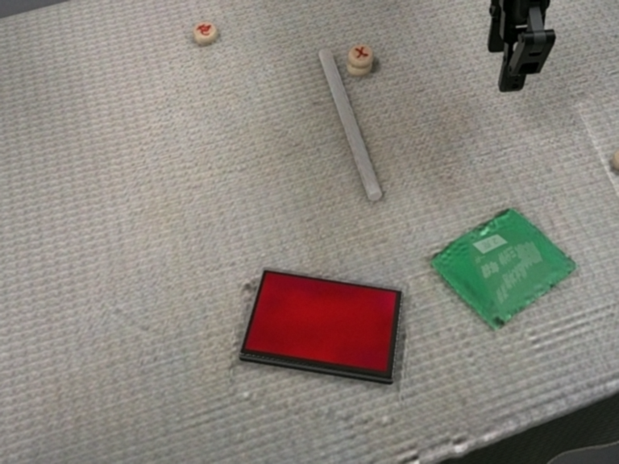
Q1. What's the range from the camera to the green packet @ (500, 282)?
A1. ~74.0 centimetres.

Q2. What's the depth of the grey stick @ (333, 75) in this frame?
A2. ~86.4 centimetres.

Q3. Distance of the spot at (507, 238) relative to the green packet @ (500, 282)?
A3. ~4.5 centimetres.

